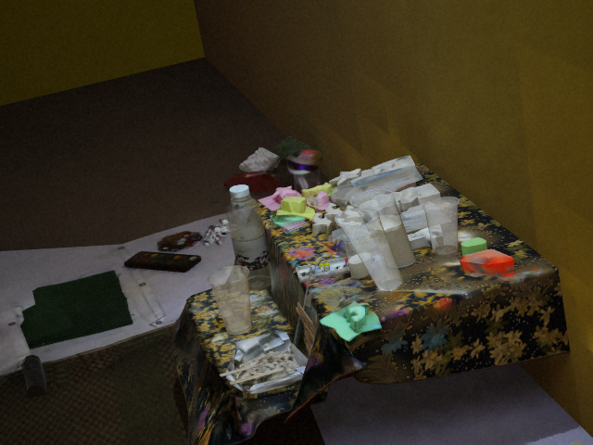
> Depth reading at the clear plastic cup at (232, 302) in meters? Just the number.
2.35
> What's the z-distance of the tall empty clear cup at (370, 246) from the camera in meters? Just the number.
2.15
> Say the depth of the spot at pixel (255, 376). Use meters. Just the number.
2.17
> Depth of the small pink rounded block at (315, 201) from the viewer in meters? Just the number.
2.61
